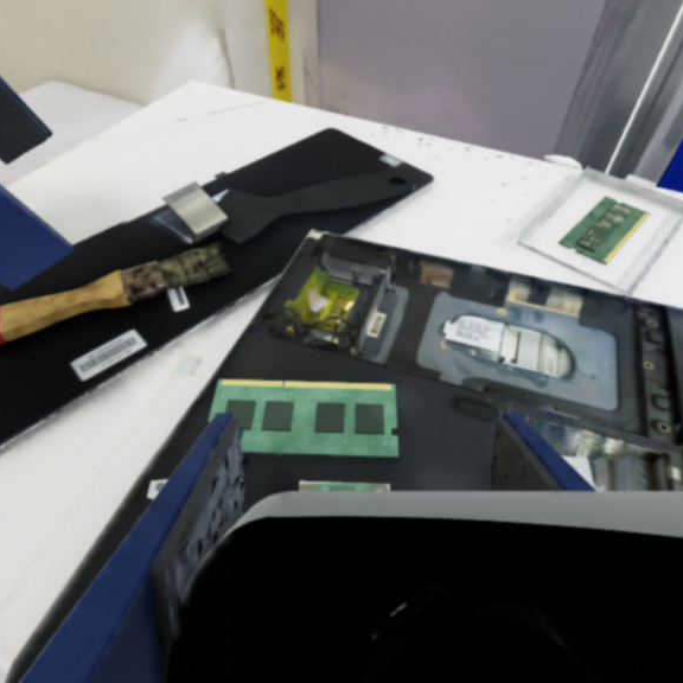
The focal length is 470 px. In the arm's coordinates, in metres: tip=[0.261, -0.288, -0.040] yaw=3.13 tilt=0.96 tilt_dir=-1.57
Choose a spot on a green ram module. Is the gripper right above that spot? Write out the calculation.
Green ram module: at (288, 423)
Where the gripper would land: (363, 509)
Error right in the picture ≈ -0.024 m
Error up in the picture ≈ 0.030 m
Picture right, in the arm's axes = (cos(yaw), sin(yaw)) = (cos(3.13), sin(3.13)) = (-1.000, 0.012)
Picture up, in the arm's axes = (-sin(yaw), cos(yaw)) = (-0.012, -1.000)
Move = error right × picture right + error up × picture up = -0.024 × (-1.000, 0.012) + 0.030 × (-0.012, -1.000) = (0.024, -0.030) m
New position = tip + move = (0.261, -0.288) + (0.024, -0.030) = (0.285, -0.318) m
Length of the move = √(0.024² + (-0.030)²) = 0.038 m
Lined up (within 0.02 m)? 0.038 ≥ 0.02, so no
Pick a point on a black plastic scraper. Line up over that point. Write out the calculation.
Black plastic scraper: at (254, 224)
Where the gripper would land: (363, 509)
Error right in the picture ≈ -0.058 m
Error up in the picture ≈ 0.181 m
Picture right, in the arm's axes = (cos(yaw), sin(yaw)) = (cos(3.13), sin(3.13)) = (-1.000, 0.012)
Picture up, in the arm's axes = (-sin(yaw), cos(yaw)) = (-0.012, -1.000)
Move = error right × picture right + error up × picture up = -0.058 × (-1.000, 0.012) + 0.181 × (-0.012, -1.000) = (0.056, -0.182) m
New position = tip + move = (0.261, -0.288) + (0.056, -0.182) = (0.317, -0.470) m
Length of the move = √(0.056² + (-0.182)²) = 0.190 m
Lined up before moving (within 0.02 m)? 0.190 ≥ 0.02, so no
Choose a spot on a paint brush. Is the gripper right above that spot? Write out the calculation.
Paint brush: at (123, 283)
Where the gripper would land: (363, 509)
Error right in the picture ≈ -0.118 m
Error up in the picture ≈ 0.127 m
Picture right, in the arm's axes = (cos(yaw), sin(yaw)) = (cos(3.13), sin(3.13)) = (-1.000, 0.012)
Picture up, in the arm's axes = (-sin(yaw), cos(yaw)) = (-0.012, -1.000)
Move = error right × picture right + error up × picture up = -0.118 × (-1.000, 0.012) + 0.127 × (-0.012, -1.000) = (0.116, -0.128) m
New position = tip + move = (0.261, -0.288) + (0.116, -0.128) = (0.377, -0.416) m
Length of the move = √(0.116² + (-0.128)²) = 0.173 m
Lined up (within 0.02 m)? 0.173 ≥ 0.02, so no
